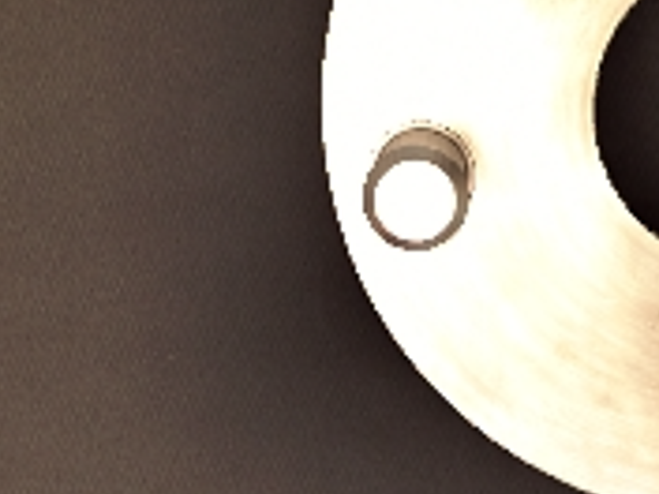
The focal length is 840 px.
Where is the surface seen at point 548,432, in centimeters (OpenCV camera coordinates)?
(3.6, 3.0, 14.2)

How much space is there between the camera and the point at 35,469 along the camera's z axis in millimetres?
165

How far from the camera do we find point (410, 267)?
0.455 feet

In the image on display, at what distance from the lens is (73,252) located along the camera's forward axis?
15.5 centimetres

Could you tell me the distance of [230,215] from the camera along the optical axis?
0.490 feet

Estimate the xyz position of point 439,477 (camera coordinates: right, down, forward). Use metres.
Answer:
(0.020, 0.040, 0.154)

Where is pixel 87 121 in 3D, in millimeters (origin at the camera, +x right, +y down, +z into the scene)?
(-42, -23, 149)

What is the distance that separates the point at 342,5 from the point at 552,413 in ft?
0.246

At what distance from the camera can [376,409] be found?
153 millimetres

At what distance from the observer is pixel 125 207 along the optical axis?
152 mm

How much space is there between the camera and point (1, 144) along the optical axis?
15.2cm

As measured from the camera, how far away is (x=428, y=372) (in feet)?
0.466

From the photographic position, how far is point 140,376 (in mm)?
158
